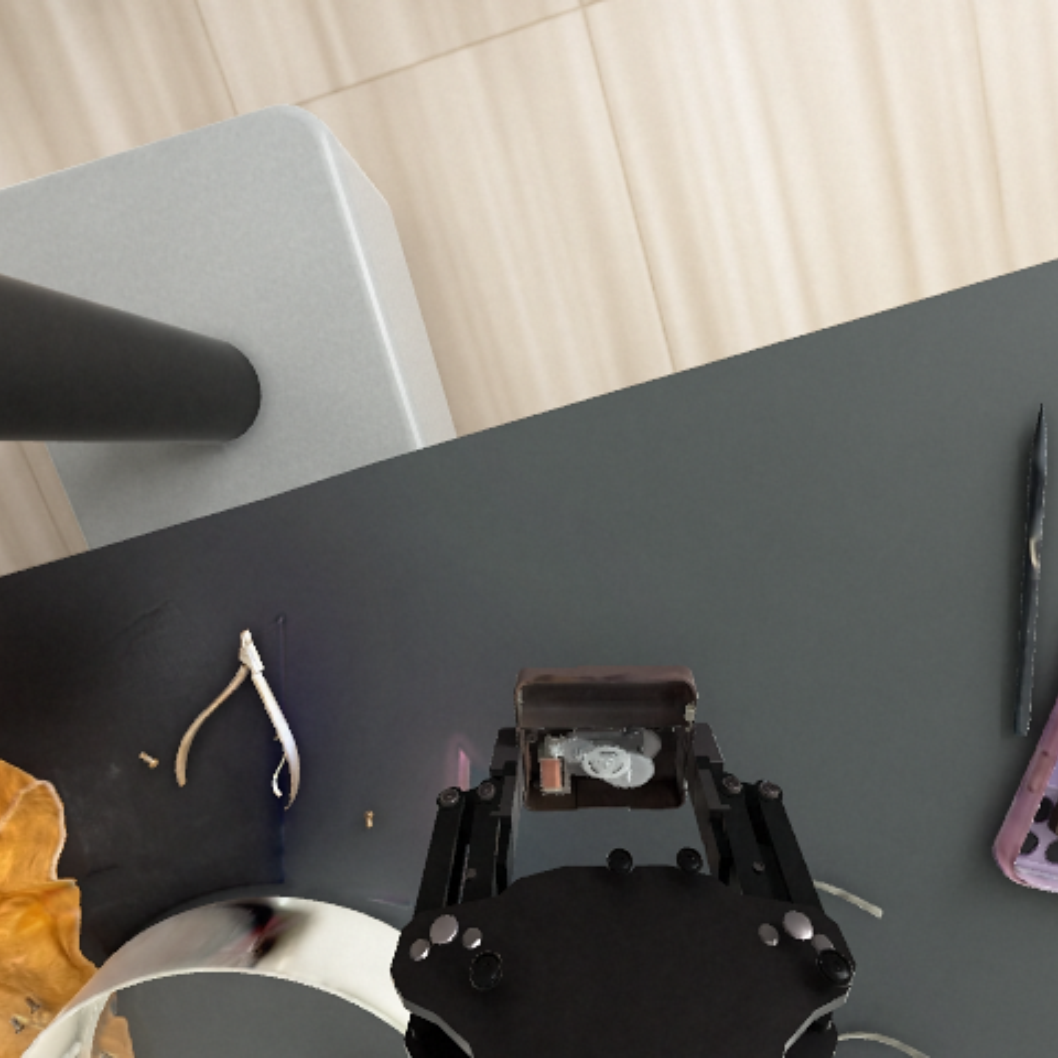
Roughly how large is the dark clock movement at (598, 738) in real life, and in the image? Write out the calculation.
Physical size ~ 5.6 cm
Edge pixels: (515, 738), (694, 738)
Size in pixels = 694 - 515 = 179 px
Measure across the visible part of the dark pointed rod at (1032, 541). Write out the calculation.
Physical size ~ 14.9 cm
Edge pixels: (1020, 735), (1042, 403)
Size in pixels = sqrt((1042 - 1020)**2 + (735 - 403)**2) = 333 px
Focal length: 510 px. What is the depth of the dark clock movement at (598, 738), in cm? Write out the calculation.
Depth = focal length * physical size / size in pixels = 510 * 5.6 / 179 = 16.0 cm
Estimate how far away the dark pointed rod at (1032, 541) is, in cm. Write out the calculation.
Depth = focal length * physical size / size in pixels = 510 * 14.9 / 333 = 22.8 cm
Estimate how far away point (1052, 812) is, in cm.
24.3
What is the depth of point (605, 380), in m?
0.894
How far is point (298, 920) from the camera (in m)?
0.241
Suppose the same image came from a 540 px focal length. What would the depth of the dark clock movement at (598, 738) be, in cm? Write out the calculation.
Depth = focal length * physical size / size in pixels = 540 * 5.6 / 179 = 16.9 cm
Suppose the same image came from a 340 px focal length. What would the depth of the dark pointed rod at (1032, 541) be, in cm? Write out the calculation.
Depth = focal length * physical size / size in pixels = 340 * 14.9 / 333 = 15.2 cm
